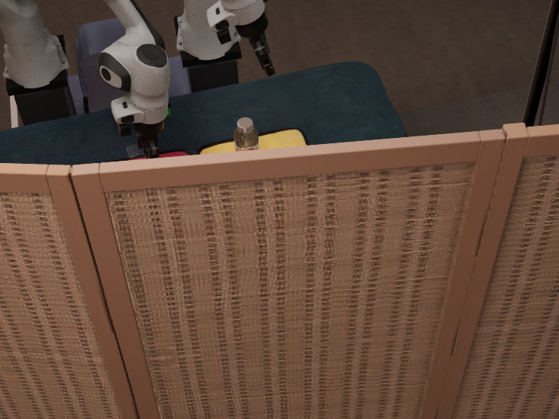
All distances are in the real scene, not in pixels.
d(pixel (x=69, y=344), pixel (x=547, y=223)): 2 feet
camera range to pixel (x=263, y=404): 5 feet
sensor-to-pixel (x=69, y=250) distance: 4 feet
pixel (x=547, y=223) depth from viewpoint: 4 feet
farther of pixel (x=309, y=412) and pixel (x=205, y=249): pixel (x=309, y=412)
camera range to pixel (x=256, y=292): 4 feet
